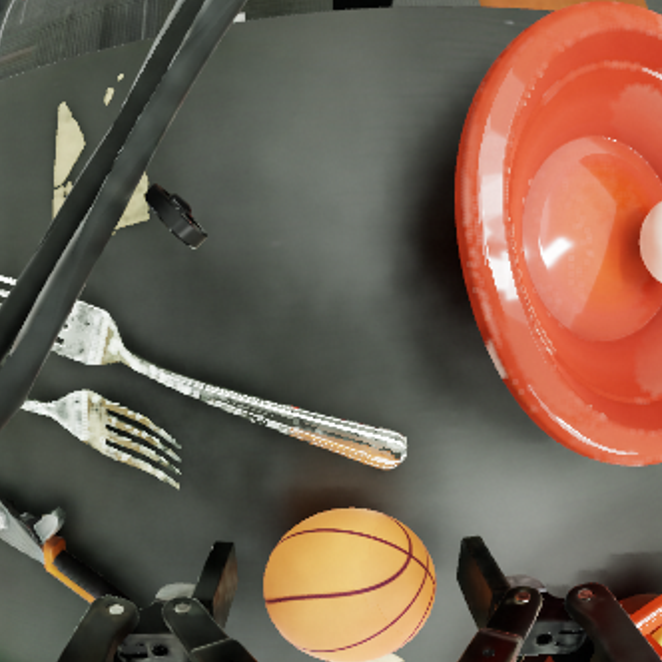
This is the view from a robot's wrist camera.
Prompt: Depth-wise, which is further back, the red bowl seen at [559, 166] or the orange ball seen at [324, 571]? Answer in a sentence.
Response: Given the red bowl seen at [559, 166] and the orange ball seen at [324, 571], the farther one from the lens is the red bowl.

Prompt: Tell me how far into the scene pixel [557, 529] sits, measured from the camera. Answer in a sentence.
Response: Pixel [557, 529] sits 18.3 centimeters from the camera.

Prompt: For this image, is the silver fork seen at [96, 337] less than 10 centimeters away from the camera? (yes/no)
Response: No.

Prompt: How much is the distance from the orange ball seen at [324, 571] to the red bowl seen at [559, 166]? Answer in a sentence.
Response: The distance from the orange ball seen at [324, 571] to the red bowl seen at [559, 166] is 18.1 centimeters.

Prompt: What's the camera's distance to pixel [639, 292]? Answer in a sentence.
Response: From the viewpoint of this photo, pixel [639, 292] is 17.2 centimeters away.

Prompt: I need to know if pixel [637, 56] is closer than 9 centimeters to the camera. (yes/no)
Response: No.

